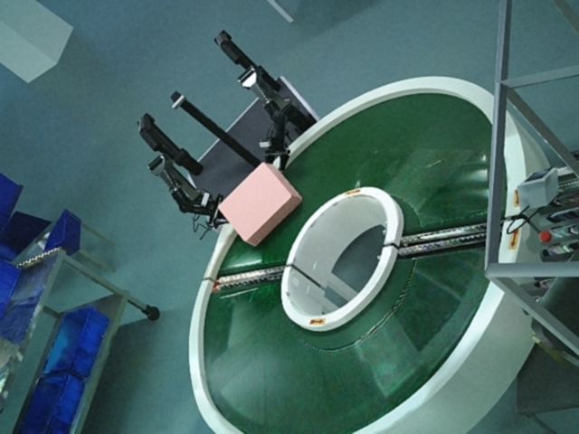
farther from lens, the blue crate at (x=66, y=387) or the pink box at (x=262, y=192) ... blue crate
farther from lens, the spot at pixel (x=213, y=178) or the spot at pixel (x=294, y=267) ... spot at pixel (x=213, y=178)
farther from lens, the spot at pixel (x=544, y=384) or the spot at pixel (x=245, y=208) ... spot at pixel (x=245, y=208)
